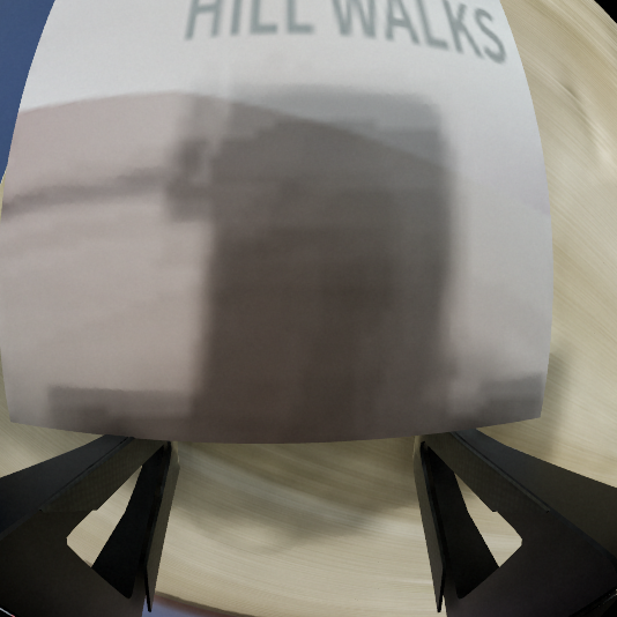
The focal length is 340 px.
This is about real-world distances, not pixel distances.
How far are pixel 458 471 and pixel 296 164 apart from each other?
7.9 centimetres

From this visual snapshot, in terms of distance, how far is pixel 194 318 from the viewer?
6.8 cm

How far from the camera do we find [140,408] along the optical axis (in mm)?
68

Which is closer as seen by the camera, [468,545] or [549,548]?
[549,548]

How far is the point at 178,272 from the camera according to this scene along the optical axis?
67mm

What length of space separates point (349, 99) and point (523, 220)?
51mm

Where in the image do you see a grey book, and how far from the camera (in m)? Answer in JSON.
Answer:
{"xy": [197, 237], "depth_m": 0.066}

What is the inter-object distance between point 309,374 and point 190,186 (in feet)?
0.157

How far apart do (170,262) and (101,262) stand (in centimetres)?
1.7

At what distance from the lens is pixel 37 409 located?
0.209ft

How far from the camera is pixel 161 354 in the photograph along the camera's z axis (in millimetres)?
68

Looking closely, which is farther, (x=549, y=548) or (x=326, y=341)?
(x=326, y=341)

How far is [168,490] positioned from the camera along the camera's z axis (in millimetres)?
82

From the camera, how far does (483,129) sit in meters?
0.067

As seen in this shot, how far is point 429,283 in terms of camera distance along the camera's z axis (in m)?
0.071

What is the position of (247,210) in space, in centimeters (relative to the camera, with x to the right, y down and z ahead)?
(-1.3, -2.0, 6.7)

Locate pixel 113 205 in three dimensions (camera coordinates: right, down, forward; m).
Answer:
(-0.043, -0.023, 0.064)
